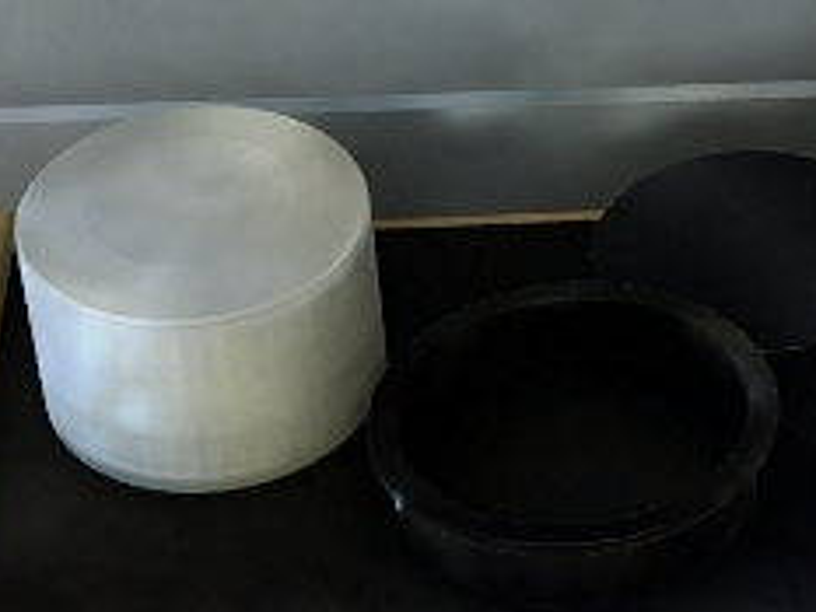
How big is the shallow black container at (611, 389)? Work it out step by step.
Physical span ≈ 6.8 cm
Edges: (368, 447), (769, 447)
Span in pixels = 769 - 368 = 401 px
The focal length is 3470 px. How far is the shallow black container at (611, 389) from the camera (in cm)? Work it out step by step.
Distance = focal length × physical span / span in pixels = 3470 × 6.8 / 401 = 58.8 cm
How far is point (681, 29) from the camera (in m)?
0.673
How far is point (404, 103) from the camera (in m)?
0.682
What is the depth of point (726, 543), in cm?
58.5
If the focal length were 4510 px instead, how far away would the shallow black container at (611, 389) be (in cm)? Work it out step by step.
Distance = focal length × physical span / span in pixels = 4510 × 6.8 / 401 = 76.5 cm
